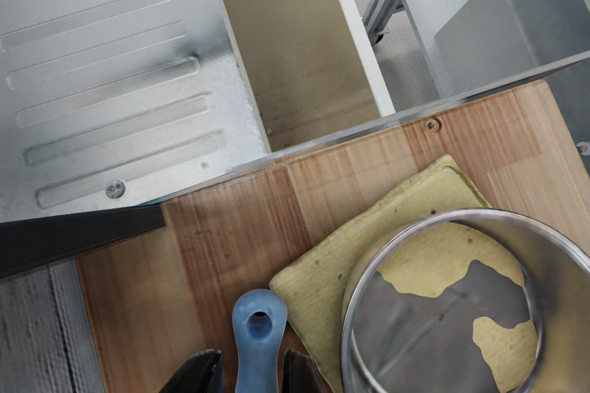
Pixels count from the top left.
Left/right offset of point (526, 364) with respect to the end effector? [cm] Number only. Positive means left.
-11.4

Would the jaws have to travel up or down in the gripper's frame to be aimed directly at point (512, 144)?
up

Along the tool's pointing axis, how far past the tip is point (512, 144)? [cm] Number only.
1.5

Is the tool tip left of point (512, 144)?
yep

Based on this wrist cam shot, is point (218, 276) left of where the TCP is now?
yep

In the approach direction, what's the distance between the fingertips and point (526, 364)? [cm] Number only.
0.8

